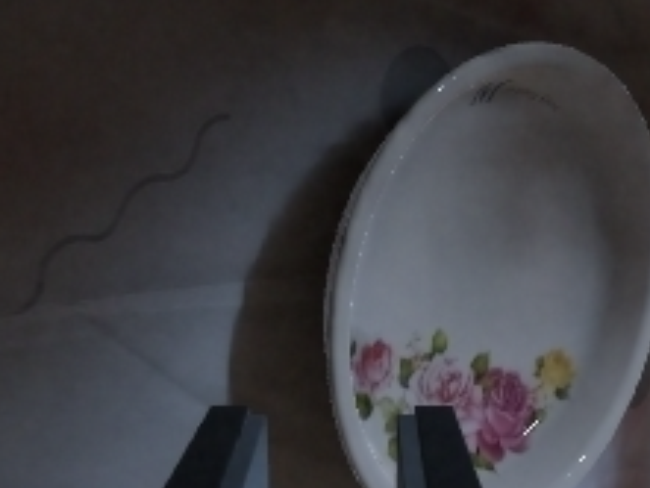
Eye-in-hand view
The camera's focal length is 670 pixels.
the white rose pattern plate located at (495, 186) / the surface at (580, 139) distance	4.2 centimetres.
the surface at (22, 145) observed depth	14.2 centimetres.
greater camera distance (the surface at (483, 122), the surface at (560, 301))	The surface at (560, 301).
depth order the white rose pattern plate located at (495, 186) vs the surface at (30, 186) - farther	The white rose pattern plate located at (495, 186).
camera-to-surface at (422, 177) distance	20.1 centimetres.
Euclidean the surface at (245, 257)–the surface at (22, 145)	6.1 centimetres.
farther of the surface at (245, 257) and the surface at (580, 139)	The surface at (580, 139).
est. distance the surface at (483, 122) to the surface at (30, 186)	13.3 centimetres.
